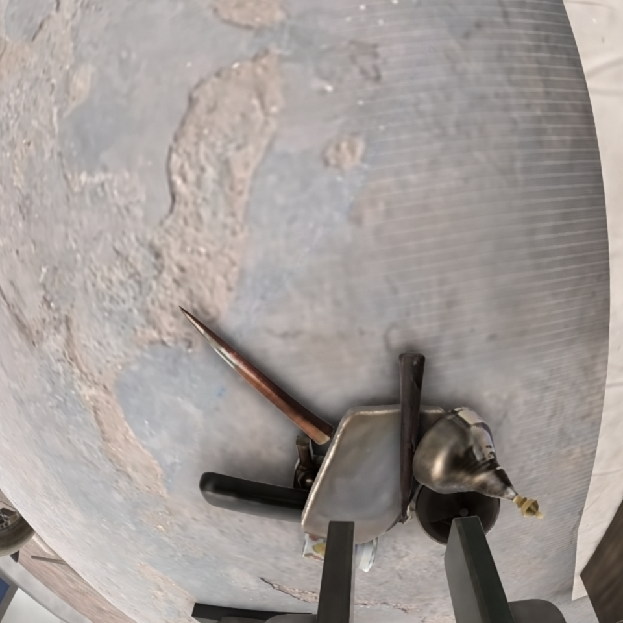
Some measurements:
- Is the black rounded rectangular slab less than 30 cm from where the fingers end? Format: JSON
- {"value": true}
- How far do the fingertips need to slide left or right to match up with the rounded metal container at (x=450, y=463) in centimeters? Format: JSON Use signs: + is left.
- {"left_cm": -3.2}
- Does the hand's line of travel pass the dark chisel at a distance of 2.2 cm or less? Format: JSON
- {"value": true}
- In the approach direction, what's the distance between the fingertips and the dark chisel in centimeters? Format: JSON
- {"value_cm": 9.0}
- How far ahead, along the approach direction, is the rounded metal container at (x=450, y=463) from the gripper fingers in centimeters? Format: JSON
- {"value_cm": 7.5}
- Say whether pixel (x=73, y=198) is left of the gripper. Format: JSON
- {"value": true}
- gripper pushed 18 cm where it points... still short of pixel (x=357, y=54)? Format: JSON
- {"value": false}
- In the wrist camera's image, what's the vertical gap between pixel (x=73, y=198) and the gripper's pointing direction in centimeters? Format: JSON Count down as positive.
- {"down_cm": -10.6}
